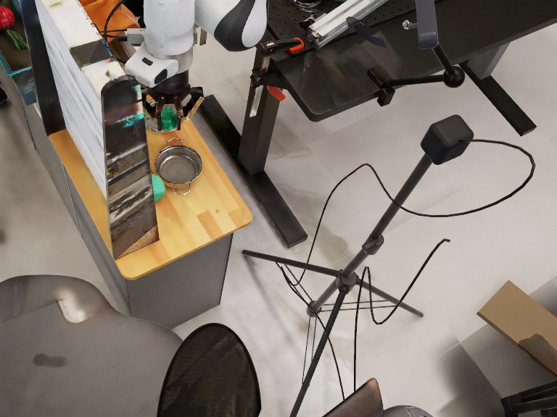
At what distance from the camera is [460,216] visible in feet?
7.119

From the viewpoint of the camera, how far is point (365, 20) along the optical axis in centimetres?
153.2

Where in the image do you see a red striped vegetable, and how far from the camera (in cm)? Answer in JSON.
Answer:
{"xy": [4, 12], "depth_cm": 136.7}

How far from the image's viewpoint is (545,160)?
234.0 centimetres

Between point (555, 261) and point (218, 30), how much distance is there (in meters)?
1.495

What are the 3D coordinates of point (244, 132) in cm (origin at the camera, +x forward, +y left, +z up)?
(198.8, 10.2, 22.8)

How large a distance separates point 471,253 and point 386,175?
37.3 cm

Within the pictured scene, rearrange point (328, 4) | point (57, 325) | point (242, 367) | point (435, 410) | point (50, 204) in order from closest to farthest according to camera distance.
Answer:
point (242, 367), point (57, 325), point (328, 4), point (435, 410), point (50, 204)

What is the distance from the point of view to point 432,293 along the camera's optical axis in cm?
201.7

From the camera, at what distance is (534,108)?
245.5 cm

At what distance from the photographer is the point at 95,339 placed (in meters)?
1.316

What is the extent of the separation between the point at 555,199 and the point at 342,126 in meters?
0.772

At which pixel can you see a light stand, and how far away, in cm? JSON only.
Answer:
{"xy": [439, 136], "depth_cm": 99.0}

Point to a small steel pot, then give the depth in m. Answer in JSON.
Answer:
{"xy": [171, 171], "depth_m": 1.424}

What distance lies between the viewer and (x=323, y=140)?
2241mm

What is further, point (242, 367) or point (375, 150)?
point (375, 150)

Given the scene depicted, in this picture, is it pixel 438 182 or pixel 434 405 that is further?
pixel 438 182

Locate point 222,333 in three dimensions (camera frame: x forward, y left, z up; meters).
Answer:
(1.064, 0.091, -0.202)

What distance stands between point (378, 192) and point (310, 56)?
0.801m

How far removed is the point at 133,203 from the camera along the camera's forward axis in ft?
3.803
